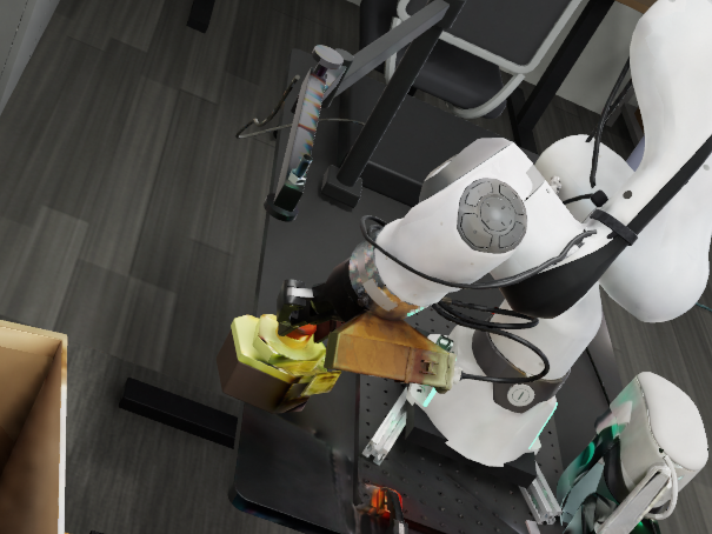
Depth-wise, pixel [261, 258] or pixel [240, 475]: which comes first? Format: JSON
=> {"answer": "pixel [240, 475]"}
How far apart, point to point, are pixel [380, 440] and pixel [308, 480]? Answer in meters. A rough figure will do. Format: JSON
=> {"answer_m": 0.1}
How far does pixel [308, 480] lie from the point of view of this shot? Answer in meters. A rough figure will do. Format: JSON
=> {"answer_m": 1.4}
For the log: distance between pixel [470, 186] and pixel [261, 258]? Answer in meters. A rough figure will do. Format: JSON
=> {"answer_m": 0.7}
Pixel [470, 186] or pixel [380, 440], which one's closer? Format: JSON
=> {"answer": "pixel [470, 186]"}
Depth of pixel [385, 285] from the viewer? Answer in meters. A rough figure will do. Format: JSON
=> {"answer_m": 1.2}
